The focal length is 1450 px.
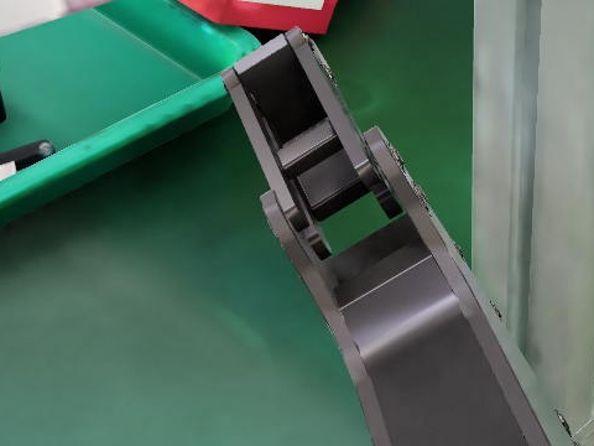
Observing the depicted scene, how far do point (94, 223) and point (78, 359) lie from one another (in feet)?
0.288

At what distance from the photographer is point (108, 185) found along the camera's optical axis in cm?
67.7

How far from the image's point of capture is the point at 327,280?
0.260 m

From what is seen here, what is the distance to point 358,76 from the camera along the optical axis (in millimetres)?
734

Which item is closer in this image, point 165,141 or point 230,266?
point 230,266

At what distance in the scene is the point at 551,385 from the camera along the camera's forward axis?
48.0 centimetres

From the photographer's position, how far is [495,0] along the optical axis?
41.2 cm

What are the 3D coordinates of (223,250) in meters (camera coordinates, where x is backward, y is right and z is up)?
(-0.634, -0.032, -0.012)

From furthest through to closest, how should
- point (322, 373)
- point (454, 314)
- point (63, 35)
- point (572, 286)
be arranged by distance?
point (63, 35)
point (322, 373)
point (572, 286)
point (454, 314)

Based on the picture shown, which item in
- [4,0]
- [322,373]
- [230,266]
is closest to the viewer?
[4,0]

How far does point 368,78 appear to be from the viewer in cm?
73.1

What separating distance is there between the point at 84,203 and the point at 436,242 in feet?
1.423

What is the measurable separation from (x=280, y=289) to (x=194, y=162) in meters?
0.102

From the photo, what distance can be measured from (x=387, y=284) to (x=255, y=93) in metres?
0.058

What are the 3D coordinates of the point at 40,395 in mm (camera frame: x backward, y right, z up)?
(-572, -101, -68)

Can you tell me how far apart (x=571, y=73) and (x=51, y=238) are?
1.024ft

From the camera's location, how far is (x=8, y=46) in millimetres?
775

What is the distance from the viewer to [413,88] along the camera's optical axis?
72.1 cm

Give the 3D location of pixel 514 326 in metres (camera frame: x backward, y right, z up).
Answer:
(-0.487, 0.073, -0.035)

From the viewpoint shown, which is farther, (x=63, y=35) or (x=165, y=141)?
(x=63, y=35)

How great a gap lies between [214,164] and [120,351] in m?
0.128

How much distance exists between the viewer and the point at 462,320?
24.1cm
